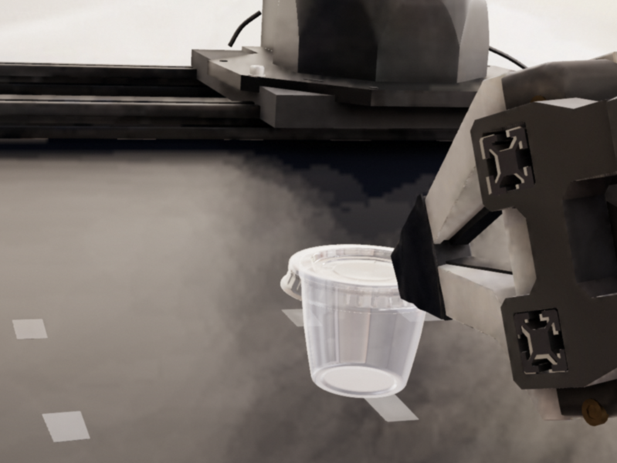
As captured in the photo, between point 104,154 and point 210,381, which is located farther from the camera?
point 104,154

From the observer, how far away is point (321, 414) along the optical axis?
347mm

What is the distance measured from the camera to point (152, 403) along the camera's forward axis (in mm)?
348

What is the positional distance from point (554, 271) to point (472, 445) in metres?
0.139

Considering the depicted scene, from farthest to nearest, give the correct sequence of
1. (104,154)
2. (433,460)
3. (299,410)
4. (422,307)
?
(104,154) → (299,410) → (433,460) → (422,307)

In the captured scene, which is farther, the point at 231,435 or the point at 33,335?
the point at 33,335

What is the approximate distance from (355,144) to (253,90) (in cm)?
6.8

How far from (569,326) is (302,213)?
380mm

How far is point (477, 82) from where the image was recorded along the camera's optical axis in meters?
0.776

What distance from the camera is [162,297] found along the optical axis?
443mm

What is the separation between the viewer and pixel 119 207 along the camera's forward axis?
22.43 inches

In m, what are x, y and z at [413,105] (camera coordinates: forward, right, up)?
(0.719, 0.058, 0.070)

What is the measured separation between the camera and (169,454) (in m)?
0.316

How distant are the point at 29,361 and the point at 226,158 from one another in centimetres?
33.2

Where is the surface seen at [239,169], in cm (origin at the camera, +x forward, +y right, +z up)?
(66.7, -3.6, 3.2)

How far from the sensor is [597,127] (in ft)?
0.632

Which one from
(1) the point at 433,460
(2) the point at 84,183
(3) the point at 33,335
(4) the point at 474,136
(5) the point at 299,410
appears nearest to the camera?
(4) the point at 474,136

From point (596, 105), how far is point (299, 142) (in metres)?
0.566

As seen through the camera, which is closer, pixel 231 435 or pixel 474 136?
pixel 474 136

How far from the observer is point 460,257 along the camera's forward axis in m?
0.278

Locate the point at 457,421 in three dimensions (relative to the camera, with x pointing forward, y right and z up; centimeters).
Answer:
(34.8, 4.0, -5.1)

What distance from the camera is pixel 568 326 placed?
0.663 ft

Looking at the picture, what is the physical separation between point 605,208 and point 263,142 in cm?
55.2
